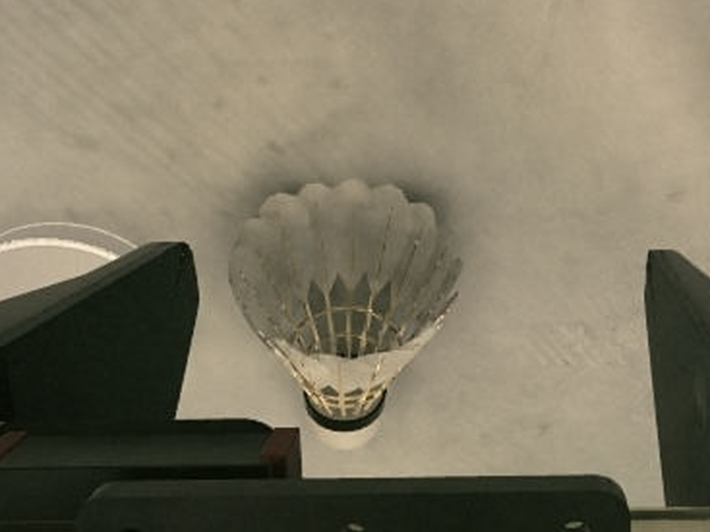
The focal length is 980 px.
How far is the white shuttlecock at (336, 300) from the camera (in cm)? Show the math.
True size ≈ 6.0 cm
Edges: (238, 239), (418, 350)
Size in the image = sqrt((418 - 238)^2 + (350 - 239)^2) = 211 px
Depth = focal length * true size / size in the image = 980 * 6.0 / 211 = 27.9 cm
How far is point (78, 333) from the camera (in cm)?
13.7
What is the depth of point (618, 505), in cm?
8.7
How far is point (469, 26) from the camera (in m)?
0.265
